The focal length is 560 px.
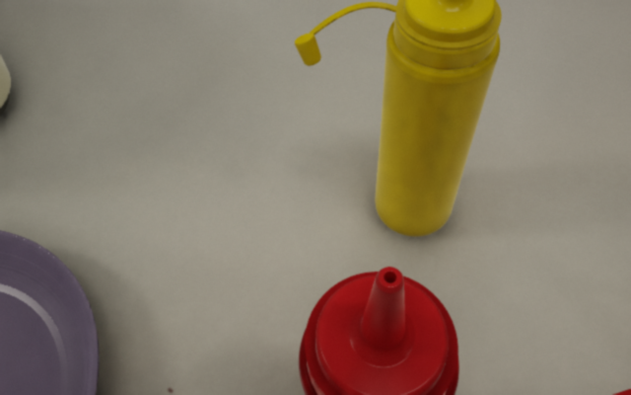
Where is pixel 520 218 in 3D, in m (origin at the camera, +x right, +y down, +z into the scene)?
(0.124, 0.013, 0.338)

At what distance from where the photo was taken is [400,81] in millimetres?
236

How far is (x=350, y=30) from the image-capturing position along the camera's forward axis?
437 mm

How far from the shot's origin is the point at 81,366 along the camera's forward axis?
0.950ft

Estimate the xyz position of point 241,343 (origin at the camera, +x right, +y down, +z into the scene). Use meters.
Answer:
(-0.041, 0.079, 0.304)

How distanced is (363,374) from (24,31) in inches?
17.42

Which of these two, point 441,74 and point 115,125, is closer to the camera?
point 441,74

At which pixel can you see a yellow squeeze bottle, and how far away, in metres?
[445,101], 0.233 metres

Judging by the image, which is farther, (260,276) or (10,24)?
(10,24)

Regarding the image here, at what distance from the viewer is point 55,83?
0.421m

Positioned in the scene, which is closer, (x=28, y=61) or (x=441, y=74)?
(x=441, y=74)

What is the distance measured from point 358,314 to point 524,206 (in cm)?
22.9

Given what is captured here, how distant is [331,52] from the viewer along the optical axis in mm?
425

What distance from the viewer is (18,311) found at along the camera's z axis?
0.316m

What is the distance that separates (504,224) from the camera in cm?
33.6

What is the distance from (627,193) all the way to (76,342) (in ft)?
1.096

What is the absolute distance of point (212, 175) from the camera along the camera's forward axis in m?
0.367

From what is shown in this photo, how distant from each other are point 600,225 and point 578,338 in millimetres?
75
